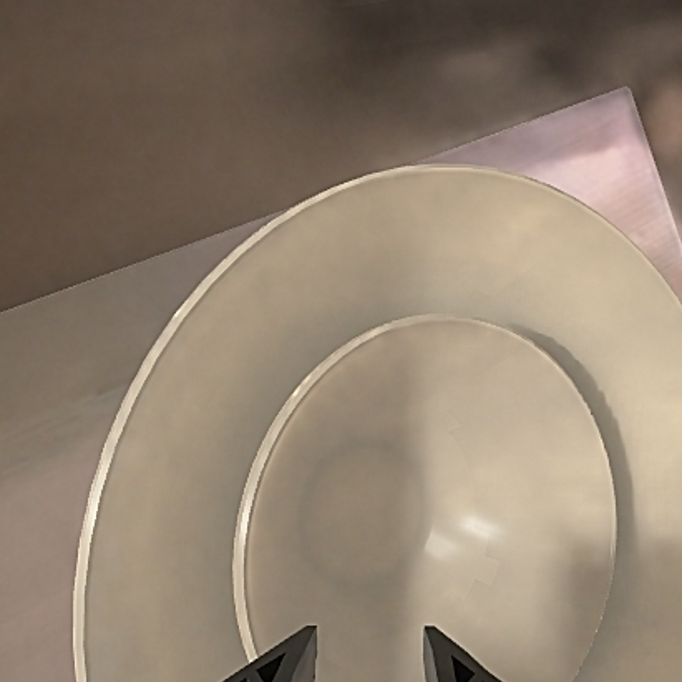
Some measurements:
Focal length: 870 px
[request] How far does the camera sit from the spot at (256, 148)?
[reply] 242 mm
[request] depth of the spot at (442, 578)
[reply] 232 mm
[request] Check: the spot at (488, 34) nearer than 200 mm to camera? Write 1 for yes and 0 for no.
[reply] 0
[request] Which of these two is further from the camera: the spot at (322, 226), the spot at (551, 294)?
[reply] the spot at (551, 294)
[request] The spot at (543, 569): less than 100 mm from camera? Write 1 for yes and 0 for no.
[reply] 0
